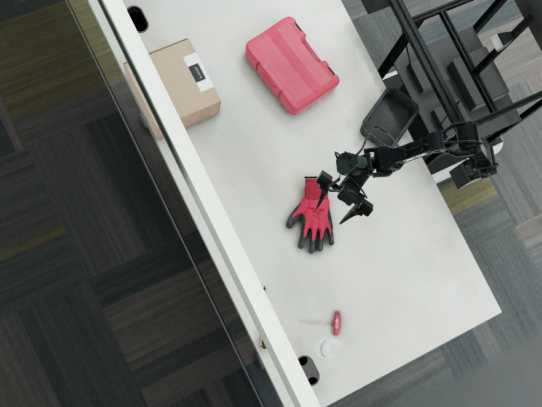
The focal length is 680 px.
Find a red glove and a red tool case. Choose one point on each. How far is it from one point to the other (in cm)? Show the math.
Red glove: at (310, 221), depth ≈ 220.1 cm
Red tool case: at (276, 66), depth ≈ 223.6 cm
Difference across the image ≈ 52.4 cm
Depth difference = 223.6 - 220.1 = 3.5 cm
Distance = √(difference across the image² + depth difference²) = √(52.4² + 3.5²) = 52.5 cm
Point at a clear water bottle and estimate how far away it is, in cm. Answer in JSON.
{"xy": [327, 342], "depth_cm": 200.8}
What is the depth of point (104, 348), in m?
2.749
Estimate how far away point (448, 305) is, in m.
2.272
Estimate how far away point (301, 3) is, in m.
2.370
